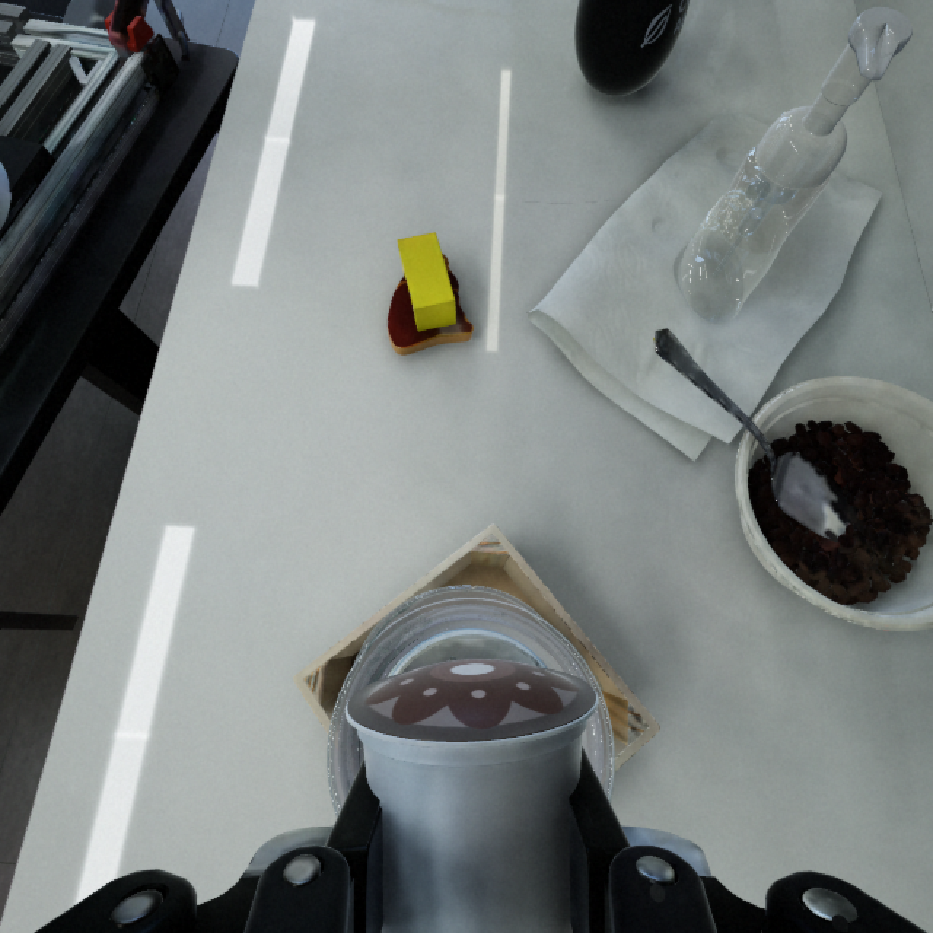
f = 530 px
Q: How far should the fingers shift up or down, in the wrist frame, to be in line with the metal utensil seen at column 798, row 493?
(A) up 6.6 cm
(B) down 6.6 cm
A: (A)
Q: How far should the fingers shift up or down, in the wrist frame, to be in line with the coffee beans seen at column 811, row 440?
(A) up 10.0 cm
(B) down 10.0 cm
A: (A)
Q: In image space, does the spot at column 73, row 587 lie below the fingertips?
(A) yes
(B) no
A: (B)
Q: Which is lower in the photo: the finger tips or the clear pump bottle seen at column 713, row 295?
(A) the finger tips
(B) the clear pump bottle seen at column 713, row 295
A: (A)
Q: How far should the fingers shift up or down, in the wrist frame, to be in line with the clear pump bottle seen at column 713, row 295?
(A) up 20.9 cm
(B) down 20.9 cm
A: (A)
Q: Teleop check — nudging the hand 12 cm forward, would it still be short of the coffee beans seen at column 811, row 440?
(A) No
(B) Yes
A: (B)
